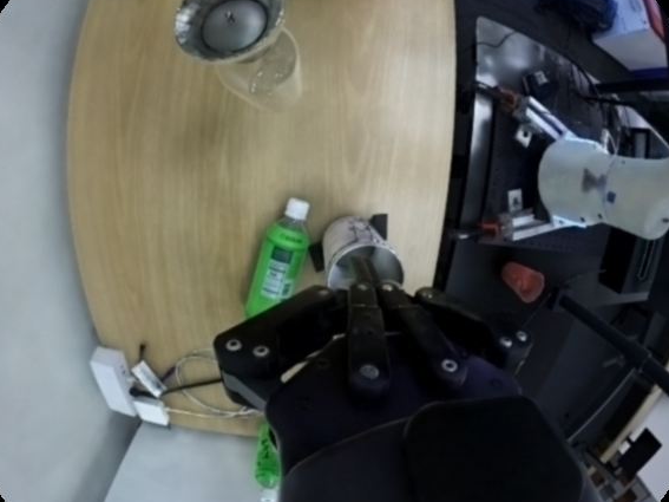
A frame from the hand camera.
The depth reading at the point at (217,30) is 15 centimetres.
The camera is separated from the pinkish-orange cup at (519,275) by 45 centimetres.
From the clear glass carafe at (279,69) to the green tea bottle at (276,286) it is 29 centimetres.
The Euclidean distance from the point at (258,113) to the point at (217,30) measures 24 centimetres.
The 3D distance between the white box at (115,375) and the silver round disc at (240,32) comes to 68 centimetres.
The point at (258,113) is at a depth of 39 centimetres.
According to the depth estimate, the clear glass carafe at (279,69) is 22 centimetres from the camera.
